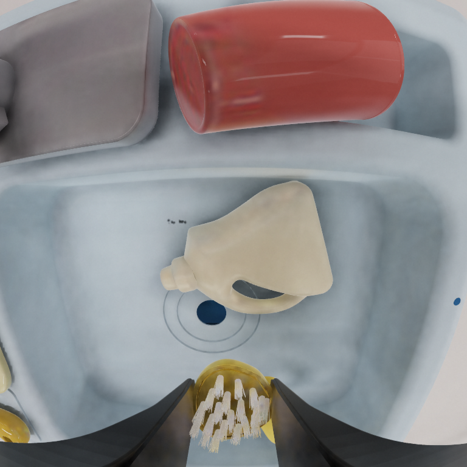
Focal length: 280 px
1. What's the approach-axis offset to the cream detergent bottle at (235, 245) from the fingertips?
The cream detergent bottle at (235, 245) is 4.4 cm ahead.
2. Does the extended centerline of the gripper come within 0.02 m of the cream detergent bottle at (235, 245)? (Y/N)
N.
